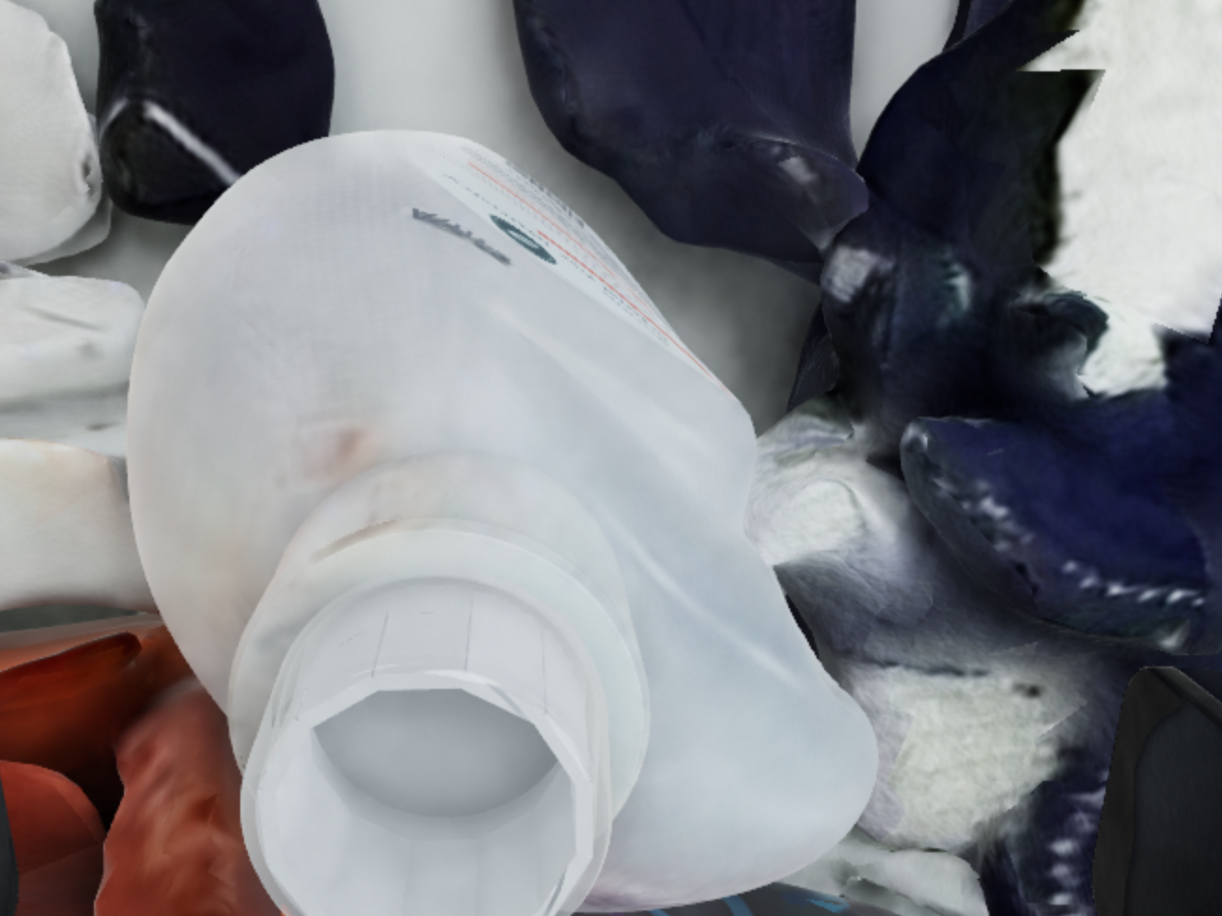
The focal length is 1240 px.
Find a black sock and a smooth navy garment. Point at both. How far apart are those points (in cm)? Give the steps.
Black sock: pixel (207, 40), depth ≈ 35.3 cm
Smooth navy garment: pixel (661, 70), depth ≈ 35.3 cm
Difference in the image plane ≈ 12.9 cm
Depth difference = 35.3 - 35.3 = 0.0 cm
Total distance = √(difference in the image plane² + depth difference²) = √(12.9² + 0.0²) = 12.9 cm
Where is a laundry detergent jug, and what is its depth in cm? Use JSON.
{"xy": [336, 391], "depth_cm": 20.0}
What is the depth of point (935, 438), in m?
0.313
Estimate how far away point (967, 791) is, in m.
0.381
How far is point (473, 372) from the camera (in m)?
0.200
